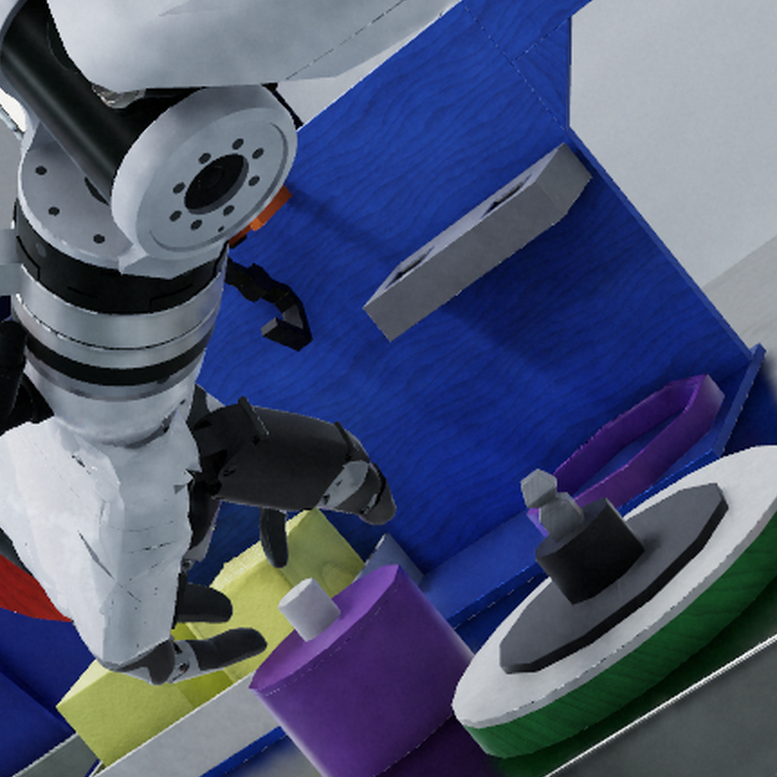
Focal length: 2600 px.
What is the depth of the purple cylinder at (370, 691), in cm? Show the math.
Actual size ≈ 7.1 cm
Edges: (301, 750), (450, 625)
Size in the image = sqrt((450 - 301)^2 + (750 - 625)^2) = 194 px
Distance = focal length * actual size / size in the image = 2600 * 7.1 / 194 = 95.2 cm
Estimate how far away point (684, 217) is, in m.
1.52
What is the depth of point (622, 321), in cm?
106.4
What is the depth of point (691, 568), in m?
0.82
